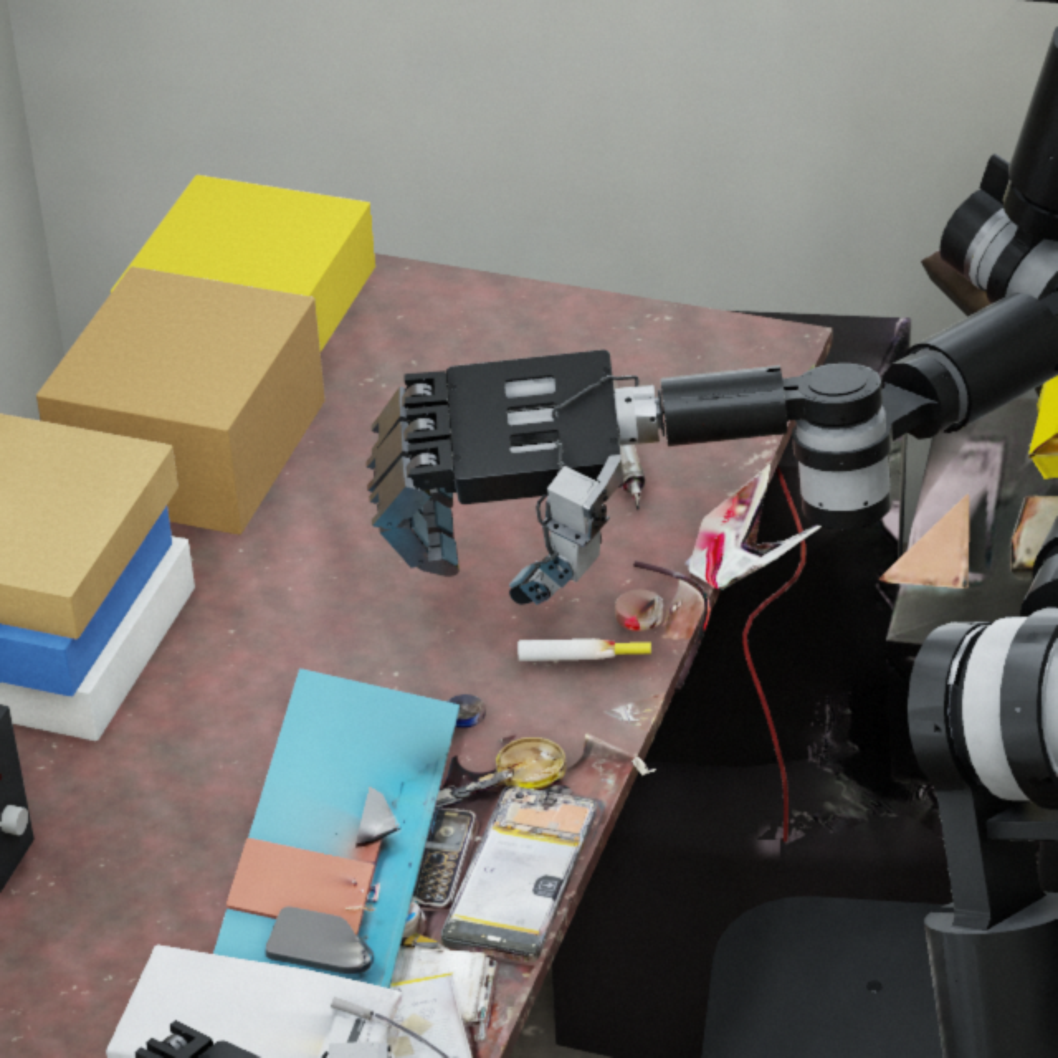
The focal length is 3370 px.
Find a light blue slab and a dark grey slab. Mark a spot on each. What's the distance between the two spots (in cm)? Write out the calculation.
Light blue slab: at (372, 733), depth ≈ 251.9 cm
Dark grey slab: at (328, 933), depth ≈ 235.9 cm
Difference in the image plane ≈ 13.2 cm
Depth difference = 251.9 - 235.9 = 16.0 cm
Total distance = sqrt(difference in the image plane^2 + depth difference^2) = sqrt(13.2^2 + 16.0^2) = 20.7 cm
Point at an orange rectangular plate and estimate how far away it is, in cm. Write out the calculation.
Location: (316, 886)
Edges: (236, 872), (366, 900)
Size in pixels = sqrt((366 - 236)^2 + (900 - 872)^2) = 133 px
Physical size ≈ 9.5 cm
Depth = focal length * physical size / size in pixels = 3370 * 9.5 / 133 = 240.7 cm
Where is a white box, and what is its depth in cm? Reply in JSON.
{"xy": [101, 696], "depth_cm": 256.8}
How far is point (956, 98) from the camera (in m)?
3.50
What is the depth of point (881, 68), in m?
3.49
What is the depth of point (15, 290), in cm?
366.5
